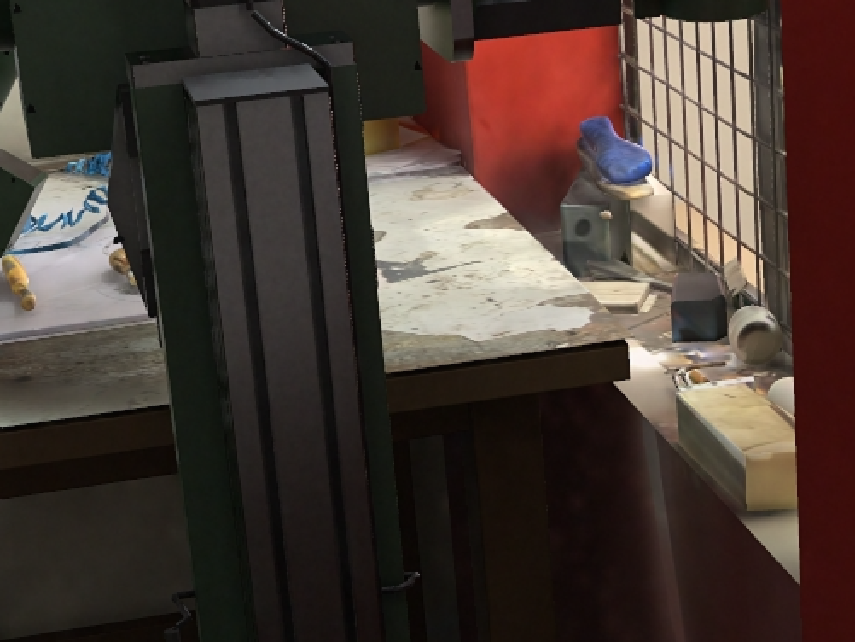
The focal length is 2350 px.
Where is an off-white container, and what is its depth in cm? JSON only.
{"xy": [765, 342], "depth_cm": 198.2}
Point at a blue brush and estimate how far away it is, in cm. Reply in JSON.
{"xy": [604, 159], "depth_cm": 225.2}
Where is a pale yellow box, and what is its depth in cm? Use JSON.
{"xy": [751, 432], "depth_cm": 171.4}
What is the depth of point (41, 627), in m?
2.823
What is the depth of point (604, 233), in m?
2.268
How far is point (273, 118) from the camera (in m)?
1.392
